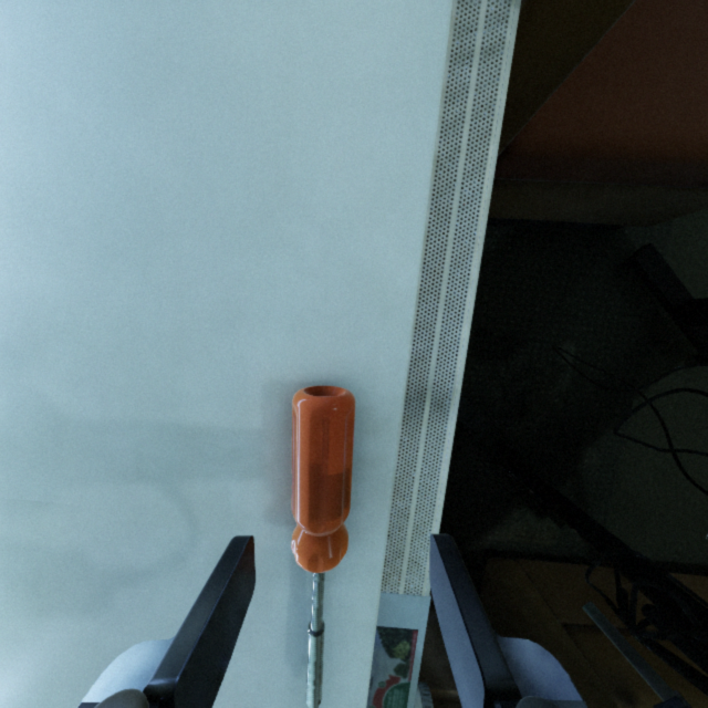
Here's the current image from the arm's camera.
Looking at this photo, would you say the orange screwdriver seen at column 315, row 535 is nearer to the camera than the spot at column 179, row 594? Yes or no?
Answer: yes
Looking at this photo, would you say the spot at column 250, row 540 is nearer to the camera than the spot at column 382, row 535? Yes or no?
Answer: yes
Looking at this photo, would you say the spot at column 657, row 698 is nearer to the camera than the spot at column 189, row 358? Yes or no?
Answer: no
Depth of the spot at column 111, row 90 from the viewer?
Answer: From where the picture was taken, the spot at column 111, row 90 is about 12.0 cm away.
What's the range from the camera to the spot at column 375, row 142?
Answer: The spot at column 375, row 142 has a depth from the camera of 12.3 cm.
